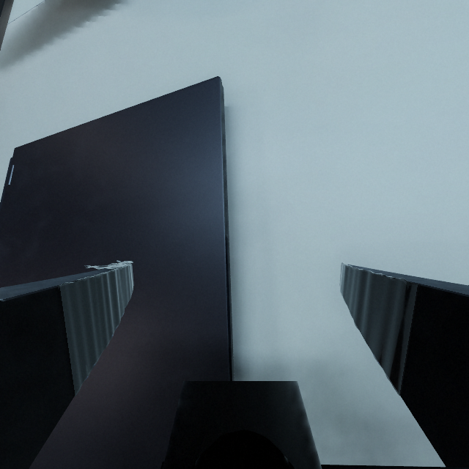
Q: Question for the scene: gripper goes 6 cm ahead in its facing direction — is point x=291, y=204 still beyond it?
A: yes
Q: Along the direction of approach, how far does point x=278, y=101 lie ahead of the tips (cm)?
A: 12.4
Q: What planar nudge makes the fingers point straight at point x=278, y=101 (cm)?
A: right 3.5 / up 10.0
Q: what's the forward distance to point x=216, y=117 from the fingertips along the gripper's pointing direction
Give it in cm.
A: 10.7
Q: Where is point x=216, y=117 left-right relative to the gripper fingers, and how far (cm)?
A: left 1.4
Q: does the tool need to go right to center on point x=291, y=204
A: yes
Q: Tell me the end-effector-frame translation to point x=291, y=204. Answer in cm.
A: right 4.0 / up 2.2 / forward 7.9
